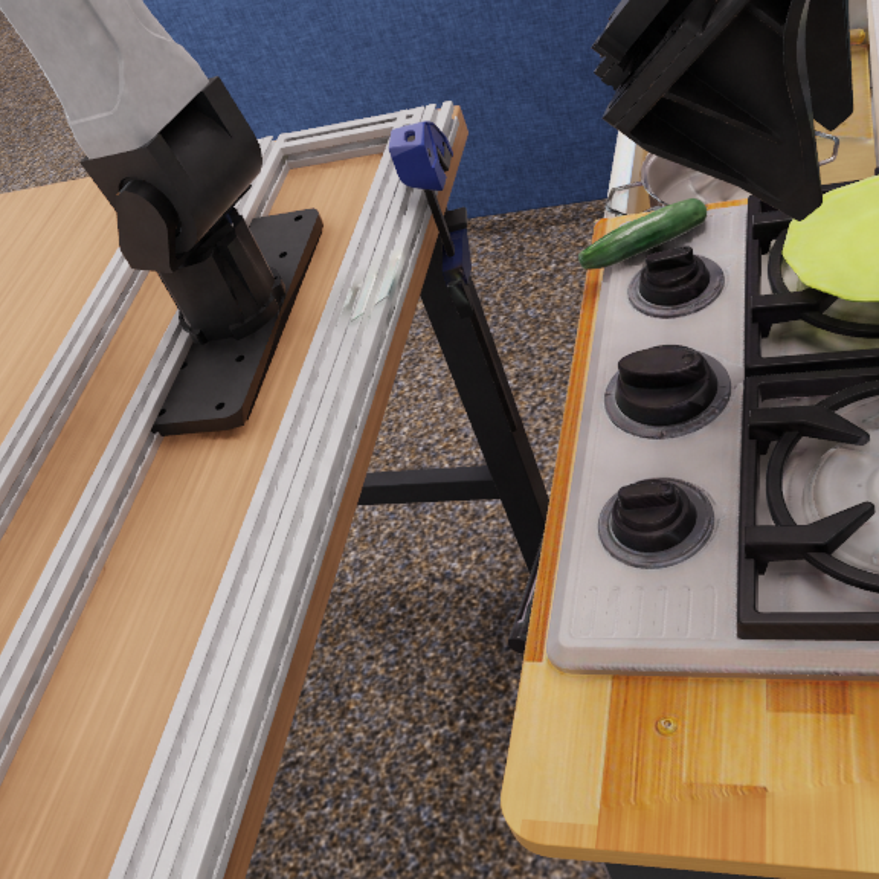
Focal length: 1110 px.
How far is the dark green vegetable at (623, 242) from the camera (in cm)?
58.7
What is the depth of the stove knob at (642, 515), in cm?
45.9
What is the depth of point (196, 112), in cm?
61.0
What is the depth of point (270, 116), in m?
1.564
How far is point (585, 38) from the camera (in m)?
1.372
